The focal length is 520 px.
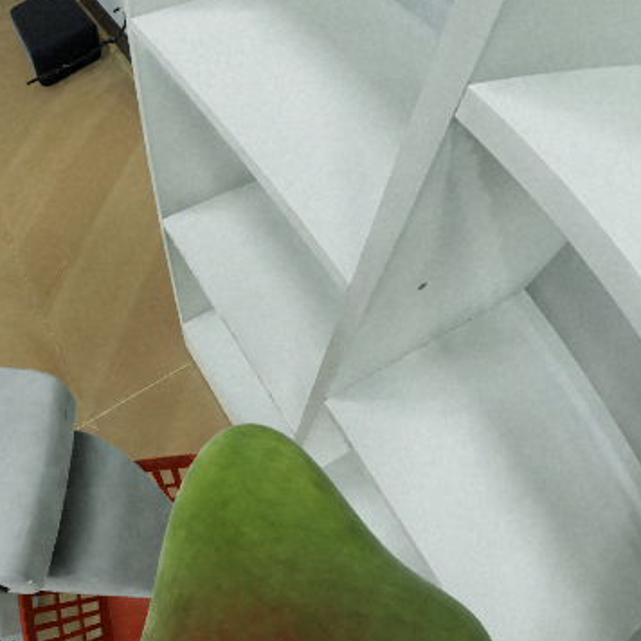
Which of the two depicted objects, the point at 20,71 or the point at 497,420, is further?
the point at 20,71

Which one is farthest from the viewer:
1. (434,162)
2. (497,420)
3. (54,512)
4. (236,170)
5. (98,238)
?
(98,238)

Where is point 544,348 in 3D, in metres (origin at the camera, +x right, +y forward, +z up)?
(0.172, 0.374, -0.016)

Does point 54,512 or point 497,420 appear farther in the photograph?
point 497,420

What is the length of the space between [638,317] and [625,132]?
0.197 ft

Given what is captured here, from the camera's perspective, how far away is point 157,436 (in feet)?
2.424

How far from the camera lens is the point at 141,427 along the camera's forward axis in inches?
29.20

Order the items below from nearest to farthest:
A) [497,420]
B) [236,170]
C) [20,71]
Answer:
1. [497,420]
2. [236,170]
3. [20,71]

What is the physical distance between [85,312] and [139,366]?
0.146 metres

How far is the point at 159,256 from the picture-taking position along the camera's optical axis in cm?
88.9

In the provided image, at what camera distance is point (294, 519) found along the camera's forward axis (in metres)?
0.076

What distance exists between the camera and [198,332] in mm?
727

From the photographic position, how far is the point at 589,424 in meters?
0.350

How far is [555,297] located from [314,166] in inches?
9.61

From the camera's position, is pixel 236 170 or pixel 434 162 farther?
pixel 236 170

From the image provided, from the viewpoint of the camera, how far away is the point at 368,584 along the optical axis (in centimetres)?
6.5

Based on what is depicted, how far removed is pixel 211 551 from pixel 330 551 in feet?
0.060

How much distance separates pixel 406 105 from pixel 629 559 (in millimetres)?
345

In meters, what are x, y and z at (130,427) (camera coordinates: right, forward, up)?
(-0.290, 0.739, -0.157)

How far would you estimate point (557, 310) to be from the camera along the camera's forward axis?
39.9 cm

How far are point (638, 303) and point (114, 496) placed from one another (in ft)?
0.517

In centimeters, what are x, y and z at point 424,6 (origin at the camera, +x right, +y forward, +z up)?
(8.4, 36.8, 26.0)

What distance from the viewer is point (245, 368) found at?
0.711m
